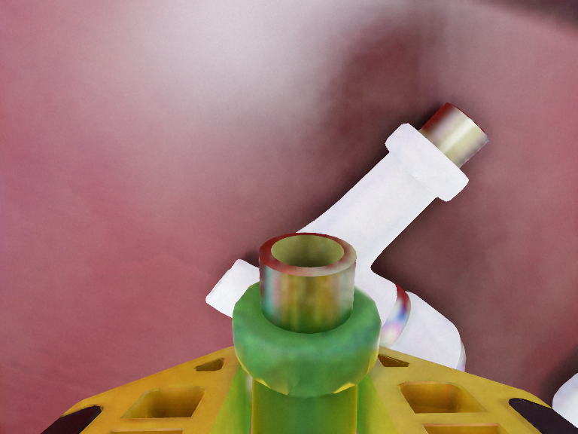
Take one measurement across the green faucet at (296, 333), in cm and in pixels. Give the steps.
Actual span ≈ 2.6 cm
Edge pixels: (232, 333), (380, 333)
Span in the image = 380 − 232 = 148 px
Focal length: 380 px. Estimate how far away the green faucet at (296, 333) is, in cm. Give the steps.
Distance = focal length × actual span ÷ span in the image = 380 × 2.6 ÷ 148 = 6.7 cm
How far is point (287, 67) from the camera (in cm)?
12.5
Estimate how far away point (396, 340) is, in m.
0.122
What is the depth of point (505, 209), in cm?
13.4
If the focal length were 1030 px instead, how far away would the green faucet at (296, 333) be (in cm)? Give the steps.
Distance = focal length × actual span ÷ span in the image = 1030 × 2.6 ÷ 148 = 18.1 cm
